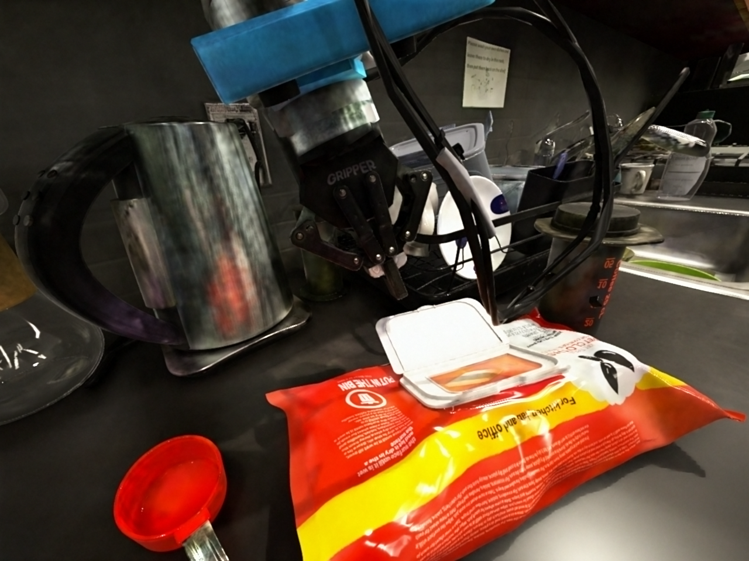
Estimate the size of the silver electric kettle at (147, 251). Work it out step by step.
Real span ≈ 20.7 cm
Edges: (106, 126), (180, 349)
Apparent span = √((180 - 106)² + (349 - 126)²) = 235 px
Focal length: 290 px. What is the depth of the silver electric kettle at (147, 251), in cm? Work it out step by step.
Distance = focal length × real span / apparent span = 290 × 20.7 / 235 = 25.5 cm
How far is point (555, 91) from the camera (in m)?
0.908
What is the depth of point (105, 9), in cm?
30.0
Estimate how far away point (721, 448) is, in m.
0.206
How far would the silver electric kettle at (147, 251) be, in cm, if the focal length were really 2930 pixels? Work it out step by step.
Distance = focal length × real span / apparent span = 2930 × 20.7 / 235 = 258.1 cm
